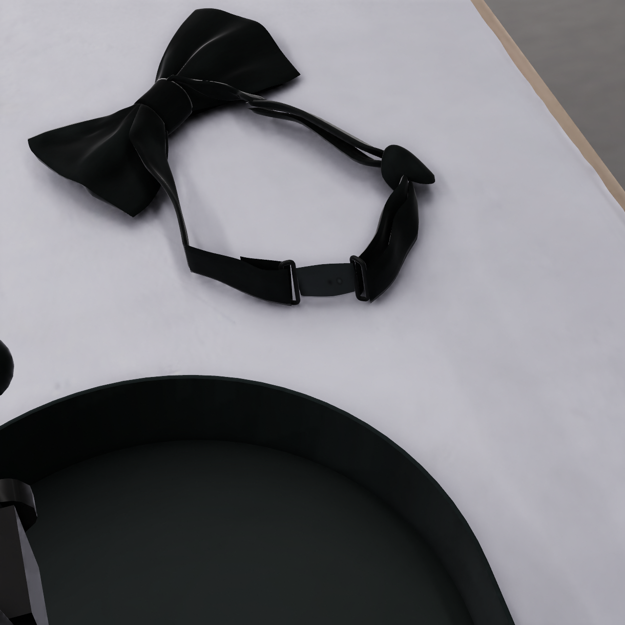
The distance of the surface at [189, 485] from the black bow tie at [238, 67] is about 17 cm.
The black bow tie at [238, 67] has a depth from the camera of 45 cm.
The distance from the camera to the surface at [92, 150] is 41 cm.
Measured in 3D, the distance from the surface at [330, 553] to the surface at [92, 150] is 16 cm.
In camera coordinates, the surface at [189, 485] has a depth of 35 cm.
